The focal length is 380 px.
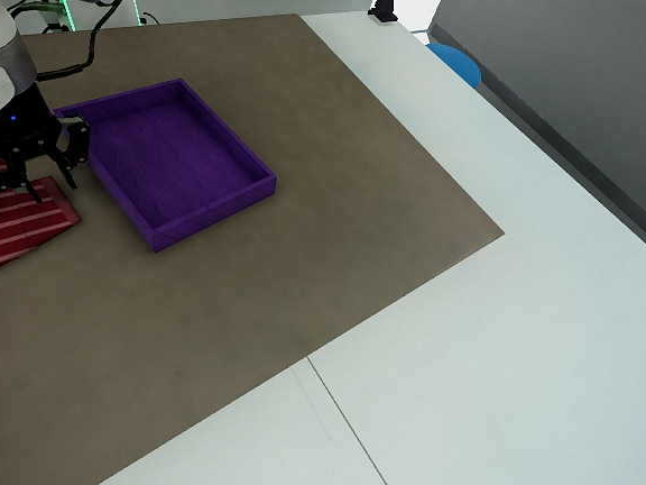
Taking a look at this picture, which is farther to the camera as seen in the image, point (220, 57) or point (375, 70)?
point (375, 70)

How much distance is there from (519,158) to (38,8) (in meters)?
1.166

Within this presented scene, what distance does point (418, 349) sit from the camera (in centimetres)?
54.6

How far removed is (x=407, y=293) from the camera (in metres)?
0.594

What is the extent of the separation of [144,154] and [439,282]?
53.4 centimetres

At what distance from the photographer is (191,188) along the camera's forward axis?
0.619m

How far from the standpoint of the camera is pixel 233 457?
0.429 meters

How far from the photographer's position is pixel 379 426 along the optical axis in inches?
18.77

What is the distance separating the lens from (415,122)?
0.862 metres

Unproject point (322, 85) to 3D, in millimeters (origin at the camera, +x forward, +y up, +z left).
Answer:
(861, 359, 0)

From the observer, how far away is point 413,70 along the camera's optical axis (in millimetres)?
994

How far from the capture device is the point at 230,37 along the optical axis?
2.922 feet

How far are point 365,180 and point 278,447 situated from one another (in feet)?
1.548

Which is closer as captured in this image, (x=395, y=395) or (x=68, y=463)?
(x=68, y=463)

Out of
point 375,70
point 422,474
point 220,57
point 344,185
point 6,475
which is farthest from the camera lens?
point 375,70

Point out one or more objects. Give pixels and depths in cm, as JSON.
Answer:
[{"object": "box", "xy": [140, 166], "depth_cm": 62.2}]

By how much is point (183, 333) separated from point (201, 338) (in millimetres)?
23

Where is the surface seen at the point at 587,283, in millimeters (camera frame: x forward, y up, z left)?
(690, -78, -505)
